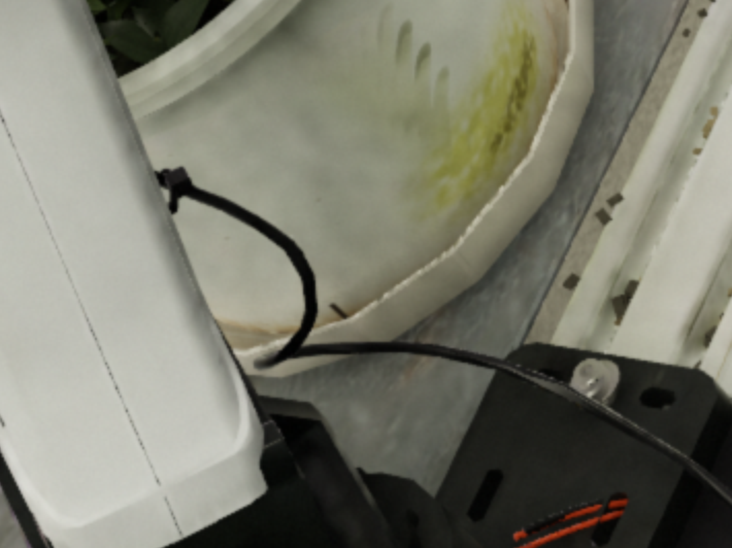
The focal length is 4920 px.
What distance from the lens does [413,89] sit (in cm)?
127.9

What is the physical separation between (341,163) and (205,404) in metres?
0.202

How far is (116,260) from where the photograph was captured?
105.6 centimetres

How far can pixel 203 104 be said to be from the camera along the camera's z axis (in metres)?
1.244

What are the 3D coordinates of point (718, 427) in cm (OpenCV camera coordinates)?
(8.8, 3.8, 123.1)

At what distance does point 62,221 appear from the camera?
3.423 ft

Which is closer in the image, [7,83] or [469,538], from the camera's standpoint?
[7,83]

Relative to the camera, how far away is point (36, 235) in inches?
41.06

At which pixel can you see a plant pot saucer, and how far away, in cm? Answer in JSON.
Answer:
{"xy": [462, 270], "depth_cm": 131.3}

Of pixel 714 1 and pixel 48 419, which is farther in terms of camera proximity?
pixel 714 1

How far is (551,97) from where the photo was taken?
4.319ft

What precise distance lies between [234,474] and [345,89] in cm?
19.1

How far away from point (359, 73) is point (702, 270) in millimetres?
107

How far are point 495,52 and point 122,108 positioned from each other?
27.3 cm

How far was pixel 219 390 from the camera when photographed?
1088 millimetres

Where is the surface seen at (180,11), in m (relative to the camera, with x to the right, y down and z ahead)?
(-0.046, -0.066, 1.231)

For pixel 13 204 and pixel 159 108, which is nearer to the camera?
pixel 13 204

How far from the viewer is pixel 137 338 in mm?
1071
